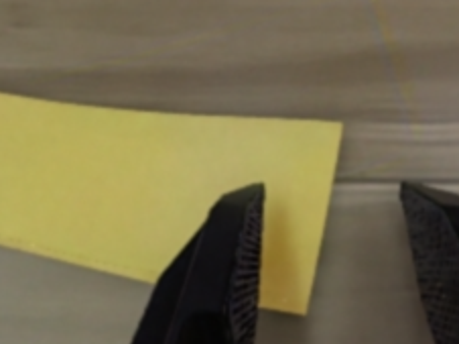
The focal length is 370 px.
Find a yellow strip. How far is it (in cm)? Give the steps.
Pixel: (141, 186)
Endpoints: (88, 266), (119, 110)
Apparent span = sqrt((119 - 88)^2 + (266 - 110)^2) = 159 px
Physical span: about 5.5 cm
Distance = focal length * physical span / apparent span = 370 * 5.5 / 159 = 12.8 cm
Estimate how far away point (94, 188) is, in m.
0.13
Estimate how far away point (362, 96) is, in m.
0.14
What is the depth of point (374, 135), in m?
0.13
